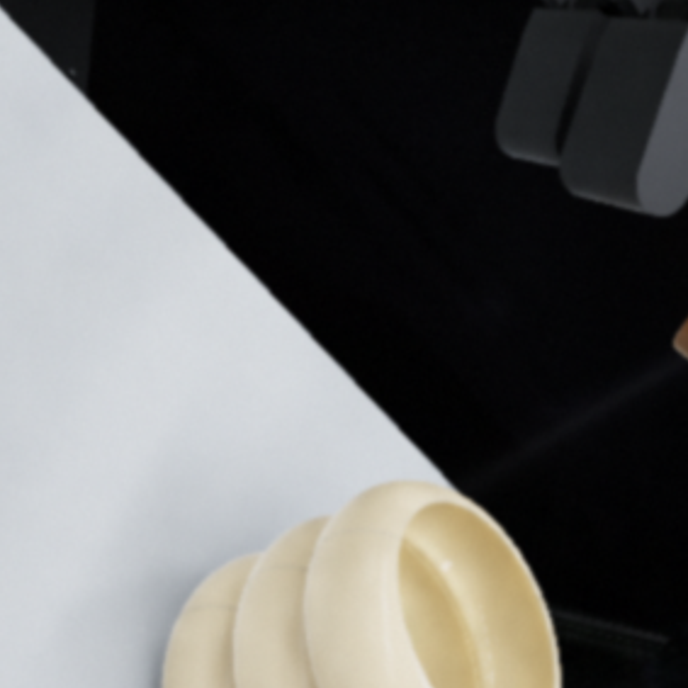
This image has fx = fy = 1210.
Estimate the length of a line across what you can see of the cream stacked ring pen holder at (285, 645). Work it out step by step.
Actual span ≈ 13.1 cm
Edge pixels: (168, 645), (556, 645)
Span in the image = 556 - 168 = 388 px
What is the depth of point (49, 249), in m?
0.447
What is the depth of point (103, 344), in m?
0.446
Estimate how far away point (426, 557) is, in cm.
43.2
